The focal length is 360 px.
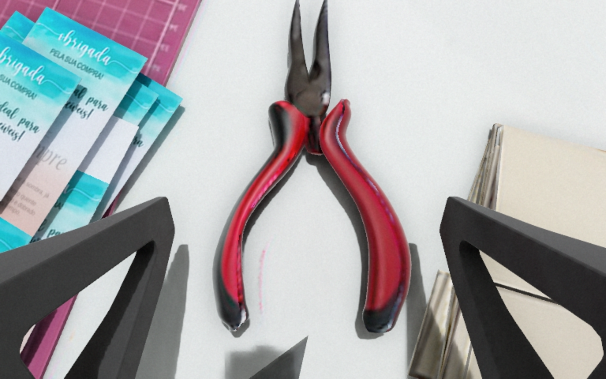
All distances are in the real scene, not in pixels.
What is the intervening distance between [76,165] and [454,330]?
0.153 metres

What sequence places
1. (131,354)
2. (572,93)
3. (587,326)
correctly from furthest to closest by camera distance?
1. (572,93)
2. (587,326)
3. (131,354)

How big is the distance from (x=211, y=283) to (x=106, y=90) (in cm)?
8.6

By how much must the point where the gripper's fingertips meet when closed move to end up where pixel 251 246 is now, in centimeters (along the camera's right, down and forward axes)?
(-2.2, 1.5, 2.9)

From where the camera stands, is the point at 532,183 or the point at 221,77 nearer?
the point at 532,183

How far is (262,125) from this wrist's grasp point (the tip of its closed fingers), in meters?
0.054

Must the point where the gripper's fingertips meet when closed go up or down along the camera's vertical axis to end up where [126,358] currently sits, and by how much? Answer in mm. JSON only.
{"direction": "down", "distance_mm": 34}

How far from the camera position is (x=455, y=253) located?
10.6cm

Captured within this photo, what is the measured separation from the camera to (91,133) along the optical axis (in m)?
0.137

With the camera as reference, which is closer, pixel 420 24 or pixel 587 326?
pixel 587 326

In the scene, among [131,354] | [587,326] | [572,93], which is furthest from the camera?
[572,93]

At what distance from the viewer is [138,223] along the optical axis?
93 mm

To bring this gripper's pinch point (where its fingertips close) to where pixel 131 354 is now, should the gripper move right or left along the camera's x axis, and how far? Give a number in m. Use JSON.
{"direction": "left", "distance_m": 0.045}

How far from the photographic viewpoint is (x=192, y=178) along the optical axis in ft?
0.490

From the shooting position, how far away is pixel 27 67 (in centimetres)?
13.7

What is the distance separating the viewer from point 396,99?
153mm

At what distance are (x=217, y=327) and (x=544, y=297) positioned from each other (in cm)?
12.5

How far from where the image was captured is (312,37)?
0.157 m

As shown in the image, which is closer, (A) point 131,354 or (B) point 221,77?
(A) point 131,354

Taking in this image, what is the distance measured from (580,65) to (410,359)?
14.3cm

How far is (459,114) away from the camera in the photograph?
0.152 meters

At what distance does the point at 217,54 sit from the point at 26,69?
72 mm

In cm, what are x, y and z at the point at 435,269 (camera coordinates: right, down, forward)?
(5.3, 3.2, 14.3)

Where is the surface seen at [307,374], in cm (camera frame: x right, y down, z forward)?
(0.2, 7.1, 13.8)

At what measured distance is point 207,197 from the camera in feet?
0.486

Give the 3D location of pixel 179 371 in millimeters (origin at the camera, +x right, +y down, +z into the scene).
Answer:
(-48, 70, 139)
